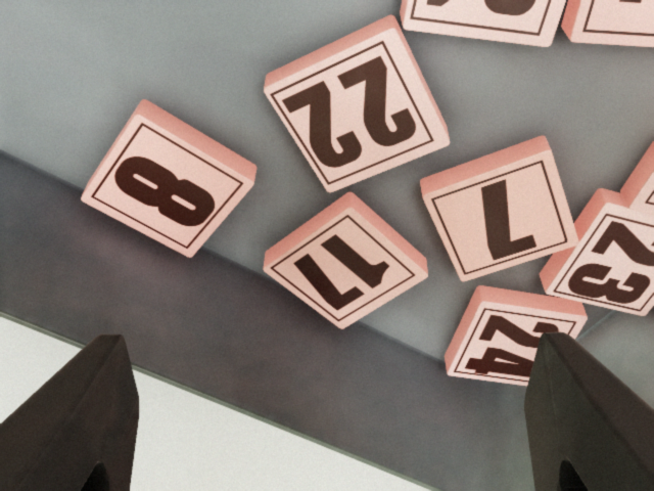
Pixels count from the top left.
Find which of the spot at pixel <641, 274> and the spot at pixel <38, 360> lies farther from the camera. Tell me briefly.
The spot at pixel <38, 360>, I'd say.
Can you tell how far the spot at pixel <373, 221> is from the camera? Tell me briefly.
17.6 cm.
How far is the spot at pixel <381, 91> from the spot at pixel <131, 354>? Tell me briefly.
Looks like 7.9 cm.
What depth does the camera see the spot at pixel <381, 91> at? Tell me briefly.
Roughly 15.1 cm.
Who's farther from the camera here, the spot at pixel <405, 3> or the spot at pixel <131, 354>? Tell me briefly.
The spot at pixel <131, 354>, by depth.
